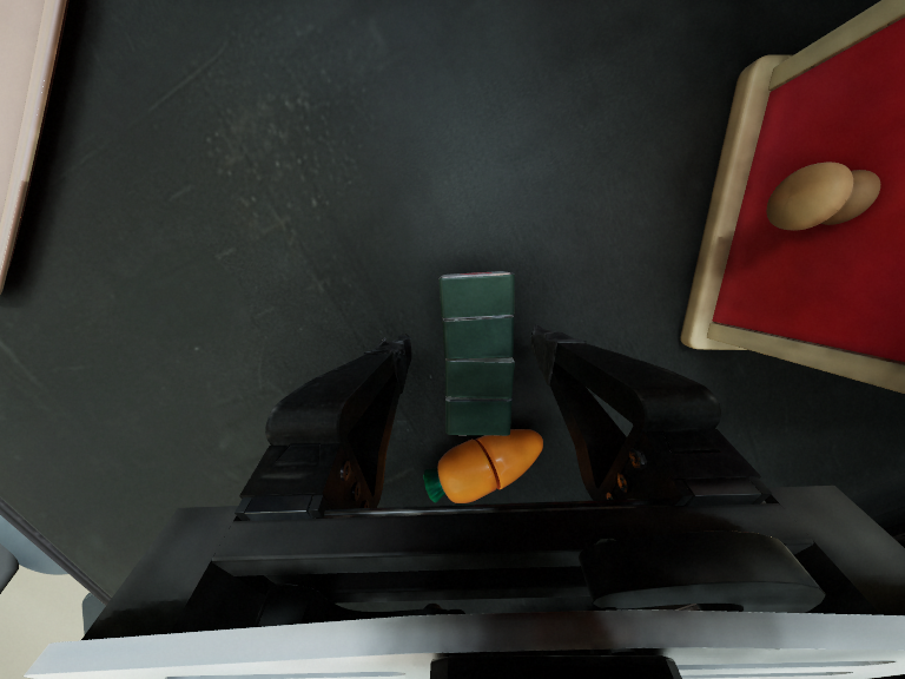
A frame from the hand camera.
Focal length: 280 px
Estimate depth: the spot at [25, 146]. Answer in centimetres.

about 14.5 cm

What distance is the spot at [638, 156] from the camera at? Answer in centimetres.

about 15.6 cm

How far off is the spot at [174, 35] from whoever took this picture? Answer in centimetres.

about 14.4 cm

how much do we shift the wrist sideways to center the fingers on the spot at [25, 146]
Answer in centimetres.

23.1 cm to the left

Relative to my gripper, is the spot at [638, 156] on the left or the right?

right

